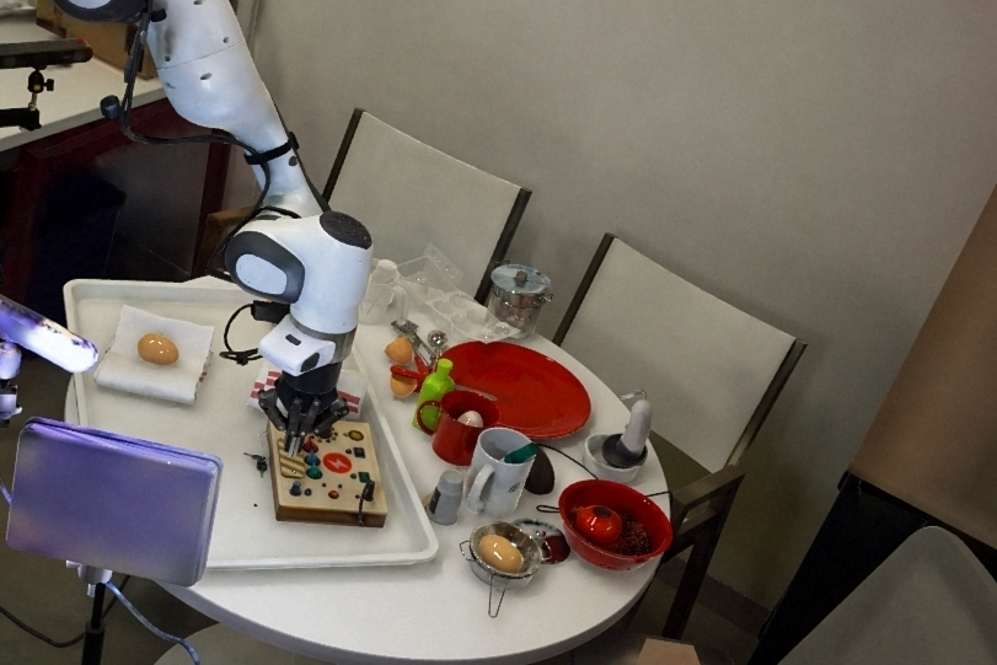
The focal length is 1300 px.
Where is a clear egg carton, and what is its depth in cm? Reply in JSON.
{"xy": [437, 291], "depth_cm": 229.7}
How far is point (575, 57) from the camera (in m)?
2.592
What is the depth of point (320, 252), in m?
1.564
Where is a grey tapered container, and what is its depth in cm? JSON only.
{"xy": [449, 495], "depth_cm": 178.7}
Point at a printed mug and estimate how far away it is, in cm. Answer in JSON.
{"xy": [491, 497], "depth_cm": 182.9}
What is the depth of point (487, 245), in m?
2.731
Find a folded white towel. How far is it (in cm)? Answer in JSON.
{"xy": [185, 379], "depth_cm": 190.1}
